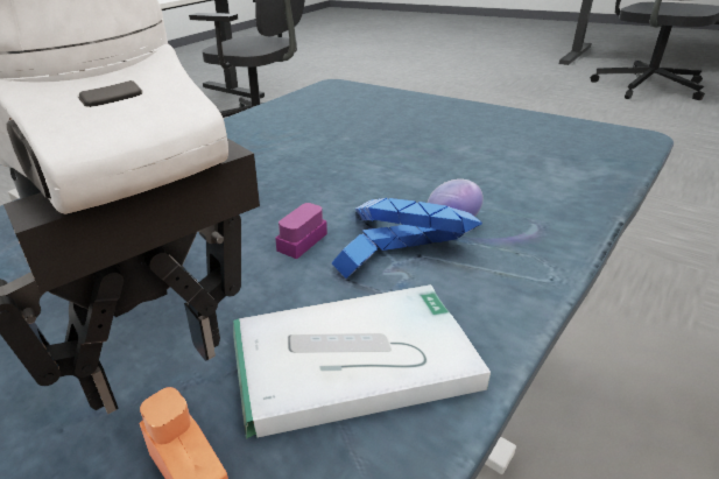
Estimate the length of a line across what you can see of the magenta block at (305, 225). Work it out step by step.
Physical size ≈ 7.2 cm
Endpoints: (276, 250), (322, 211)
Apparent size = √((322 − 276)² + (250 − 211)²) = 60 px
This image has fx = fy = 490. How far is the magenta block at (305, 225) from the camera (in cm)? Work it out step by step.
Depth = focal length × physical size / apparent size = 490 × 7.2 / 60 = 58.8 cm
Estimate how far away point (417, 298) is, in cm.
47.2
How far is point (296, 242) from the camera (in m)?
0.569
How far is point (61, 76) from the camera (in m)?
0.179
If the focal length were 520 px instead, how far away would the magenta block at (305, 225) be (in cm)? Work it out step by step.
Depth = focal length × physical size / apparent size = 520 × 7.2 / 60 = 62.4 cm
